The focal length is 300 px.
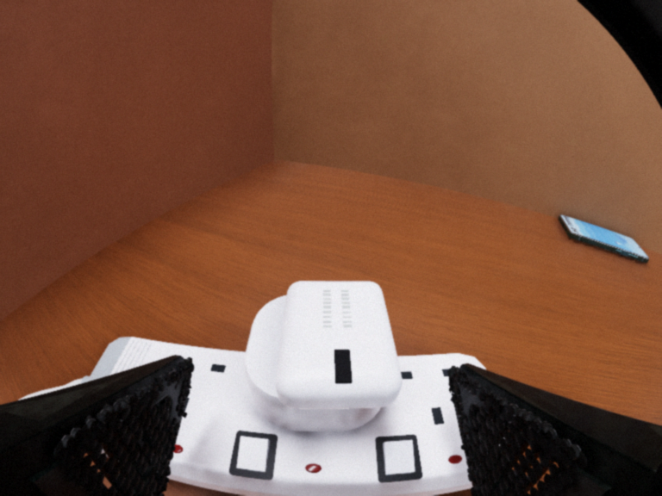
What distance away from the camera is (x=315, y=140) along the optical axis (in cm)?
47.9

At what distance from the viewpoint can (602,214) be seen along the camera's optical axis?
0.317 m

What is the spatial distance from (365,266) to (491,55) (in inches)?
12.88

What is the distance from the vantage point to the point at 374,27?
348 mm

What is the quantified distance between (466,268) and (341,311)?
0.599 ft

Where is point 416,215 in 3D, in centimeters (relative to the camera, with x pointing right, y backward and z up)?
(9.9, -33.8, 3.7)

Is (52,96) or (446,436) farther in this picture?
(52,96)

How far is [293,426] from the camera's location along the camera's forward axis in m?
0.098

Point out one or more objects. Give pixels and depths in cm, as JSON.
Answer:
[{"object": "phone", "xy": [627, 249], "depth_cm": 26.6}, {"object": "charger", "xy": [338, 356], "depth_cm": 9.0}]

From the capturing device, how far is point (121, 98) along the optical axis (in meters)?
0.233

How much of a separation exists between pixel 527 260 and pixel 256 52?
46.5 centimetres

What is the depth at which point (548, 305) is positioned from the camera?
203 mm

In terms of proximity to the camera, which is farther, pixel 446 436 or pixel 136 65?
pixel 136 65

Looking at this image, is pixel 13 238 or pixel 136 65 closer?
pixel 13 238

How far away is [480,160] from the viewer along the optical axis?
0.379 meters

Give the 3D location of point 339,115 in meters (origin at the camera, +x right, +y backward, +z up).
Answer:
(0.013, -0.440, 0.206)

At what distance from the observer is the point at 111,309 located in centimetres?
18.9

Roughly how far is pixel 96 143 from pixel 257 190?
21.7 cm
